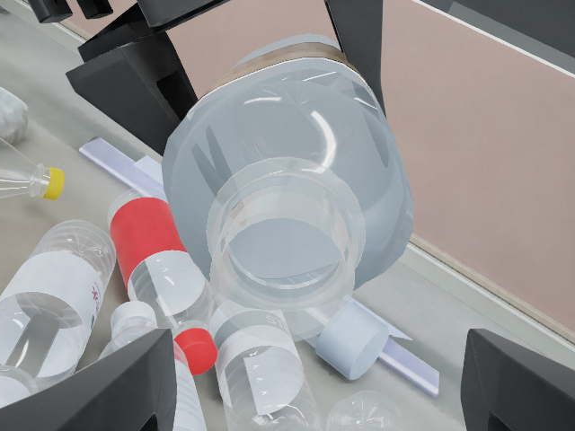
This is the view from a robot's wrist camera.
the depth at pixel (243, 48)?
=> The distance from the camera to pixel (243, 48) is 26.1 inches.
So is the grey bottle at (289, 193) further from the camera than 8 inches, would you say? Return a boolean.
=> False
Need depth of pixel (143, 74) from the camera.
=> The image puts pixel (143, 74) at a depth of 7.8 inches.
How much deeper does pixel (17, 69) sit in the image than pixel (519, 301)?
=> The depth gap between pixel (519, 301) and the farther pixel (17, 69) is 16.6 inches.
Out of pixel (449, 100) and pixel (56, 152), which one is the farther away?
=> Of pixel (449, 100) and pixel (56, 152), the more remote from the camera is pixel (56, 152).
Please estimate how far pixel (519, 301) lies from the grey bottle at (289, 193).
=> Taking depth into account, pixel (519, 301) and the grey bottle at (289, 193) are 19.1 inches apart.
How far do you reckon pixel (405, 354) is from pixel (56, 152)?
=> The straight-line distance between pixel (405, 354) and pixel (56, 152) is 17.9 inches.
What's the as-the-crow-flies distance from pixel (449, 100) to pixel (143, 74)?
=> Between pixel (449, 100) and pixel (143, 74), the distance is 16.9 inches.
